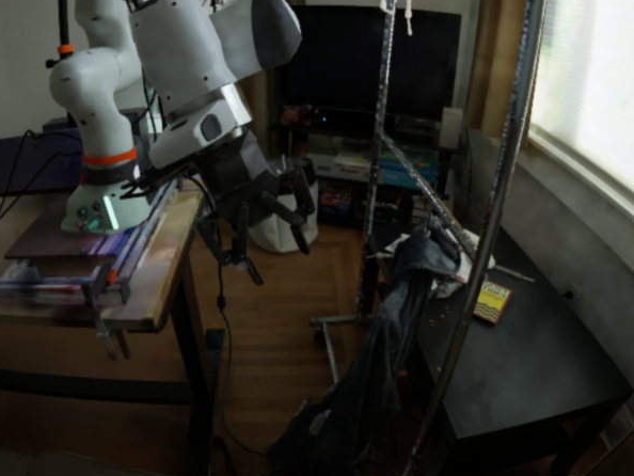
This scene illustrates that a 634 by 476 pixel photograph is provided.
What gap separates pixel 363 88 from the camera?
219.8cm

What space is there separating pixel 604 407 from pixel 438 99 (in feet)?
5.639

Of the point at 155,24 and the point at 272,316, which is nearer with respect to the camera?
the point at 155,24

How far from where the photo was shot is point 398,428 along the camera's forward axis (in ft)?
4.192

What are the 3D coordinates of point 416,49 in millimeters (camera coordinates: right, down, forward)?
(507, -989, 1992)

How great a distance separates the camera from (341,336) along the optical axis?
1670 millimetres

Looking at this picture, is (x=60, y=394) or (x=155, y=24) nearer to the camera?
(x=155, y=24)

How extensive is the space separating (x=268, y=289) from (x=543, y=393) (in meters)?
1.331

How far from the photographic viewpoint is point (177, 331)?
3.424 ft

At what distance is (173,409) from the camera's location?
4.328 ft

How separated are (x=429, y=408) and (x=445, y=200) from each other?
5.298 ft

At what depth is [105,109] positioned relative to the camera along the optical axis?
2.359 ft

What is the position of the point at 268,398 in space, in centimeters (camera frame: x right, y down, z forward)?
(-17.5, 56.0, 138.6)

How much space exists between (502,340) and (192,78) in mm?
987

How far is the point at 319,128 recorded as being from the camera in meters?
2.262

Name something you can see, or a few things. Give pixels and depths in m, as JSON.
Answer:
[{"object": "dark garment", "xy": [375, 368], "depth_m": 0.769}, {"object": "clothes rack", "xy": [494, 210], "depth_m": 0.553}]

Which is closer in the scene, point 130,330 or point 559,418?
point 130,330

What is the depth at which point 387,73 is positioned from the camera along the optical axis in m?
1.107
